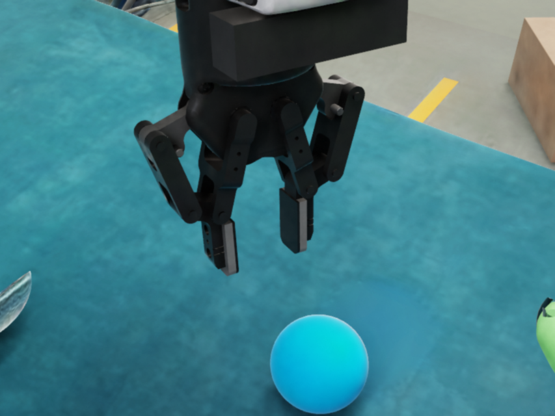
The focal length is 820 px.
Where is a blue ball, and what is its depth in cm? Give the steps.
Position in the image: (327, 353)
Endpoints: (284, 328), (354, 399)
Size in the image = √((354 − 284)² + (399 − 328)²) = 100 px
Real size ≈ 6.1 cm
Distance = focal length × real size / size in the image = 820 × 6.1 / 100 = 50.0 cm
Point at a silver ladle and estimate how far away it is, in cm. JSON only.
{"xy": [7, 304], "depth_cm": 54.7}
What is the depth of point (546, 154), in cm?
195.7
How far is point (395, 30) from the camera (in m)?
0.39
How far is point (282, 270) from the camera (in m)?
0.64
